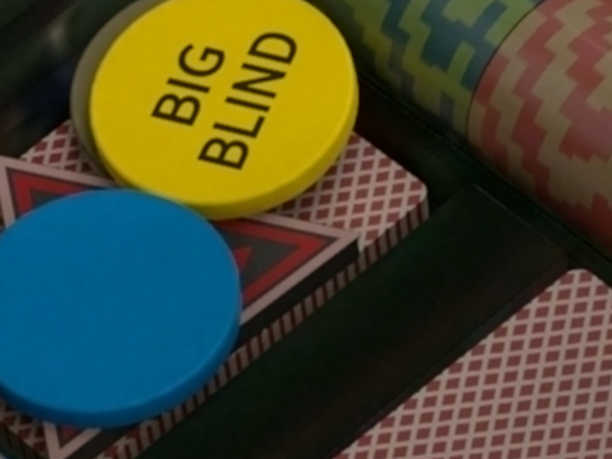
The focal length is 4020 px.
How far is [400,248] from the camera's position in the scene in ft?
2.363

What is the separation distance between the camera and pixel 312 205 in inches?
28.91

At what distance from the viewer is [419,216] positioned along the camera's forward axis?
2.413 feet

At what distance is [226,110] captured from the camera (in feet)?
2.401

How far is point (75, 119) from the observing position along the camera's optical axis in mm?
744

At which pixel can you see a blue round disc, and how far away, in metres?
(146, 281), 0.712 metres

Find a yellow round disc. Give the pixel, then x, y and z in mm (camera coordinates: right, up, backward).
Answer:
(244, 63), at (-11, 31, -737)
